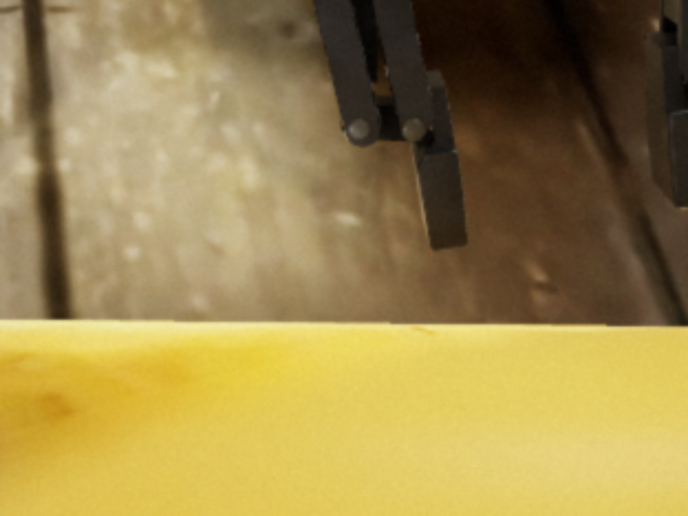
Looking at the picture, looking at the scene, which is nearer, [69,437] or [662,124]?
[69,437]

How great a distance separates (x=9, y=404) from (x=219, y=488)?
0.036 m

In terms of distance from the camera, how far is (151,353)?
0.677 ft

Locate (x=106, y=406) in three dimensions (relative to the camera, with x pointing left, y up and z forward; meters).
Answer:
(0.038, -0.024, 0.196)

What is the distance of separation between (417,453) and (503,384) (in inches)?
0.83

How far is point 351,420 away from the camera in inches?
7.77

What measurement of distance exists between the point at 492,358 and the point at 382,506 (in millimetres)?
36

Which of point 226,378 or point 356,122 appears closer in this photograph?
point 226,378

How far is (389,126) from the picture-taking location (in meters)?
0.230

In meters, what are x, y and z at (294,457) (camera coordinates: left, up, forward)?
(0.008, -0.031, 0.192)

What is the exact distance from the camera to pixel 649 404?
204 millimetres

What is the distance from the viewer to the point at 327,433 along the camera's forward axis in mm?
195

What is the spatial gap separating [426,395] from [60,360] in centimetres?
6.1

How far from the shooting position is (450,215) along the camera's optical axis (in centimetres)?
23.1

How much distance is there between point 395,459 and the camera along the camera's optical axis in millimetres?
194

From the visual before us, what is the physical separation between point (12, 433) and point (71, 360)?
17 millimetres

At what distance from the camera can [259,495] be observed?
0.189 m

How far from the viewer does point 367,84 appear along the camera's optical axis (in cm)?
22.2

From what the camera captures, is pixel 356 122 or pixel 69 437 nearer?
pixel 69 437

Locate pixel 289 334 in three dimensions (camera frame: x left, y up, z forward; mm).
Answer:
(10, -14, 217)

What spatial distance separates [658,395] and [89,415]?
0.310ft
